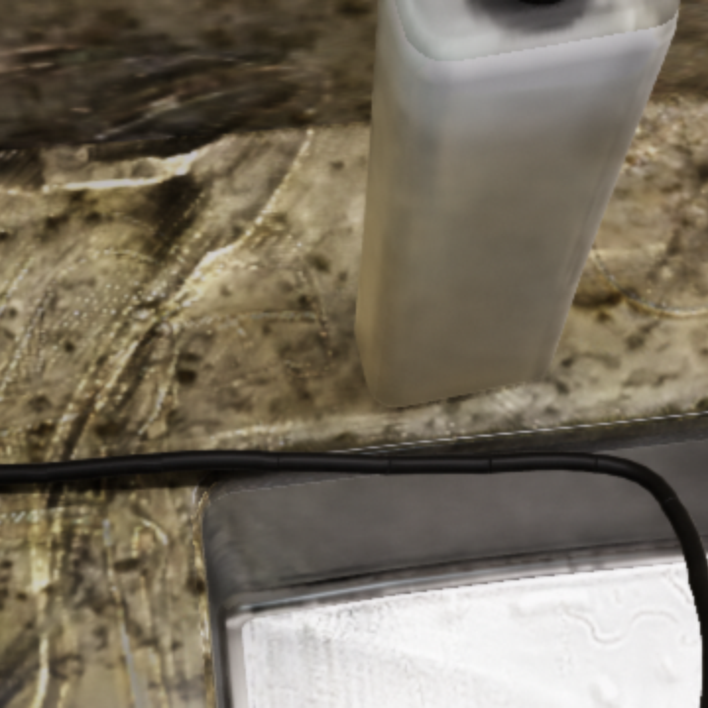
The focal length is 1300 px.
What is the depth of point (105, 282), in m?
0.45
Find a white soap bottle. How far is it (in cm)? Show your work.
Position in the image: (453, 231)
Opposite edges: (366, 191), (605, 208)
Size in the image = sqrt((605 - 366)**2 + (208 - 191)**2) = 240 px
Physical size ~ 6.4 cm
Depth = focal length * physical size / size in the image = 1300 * 6.4 / 240 = 34.7 cm
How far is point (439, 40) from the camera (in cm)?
27.2
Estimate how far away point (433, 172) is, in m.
0.31
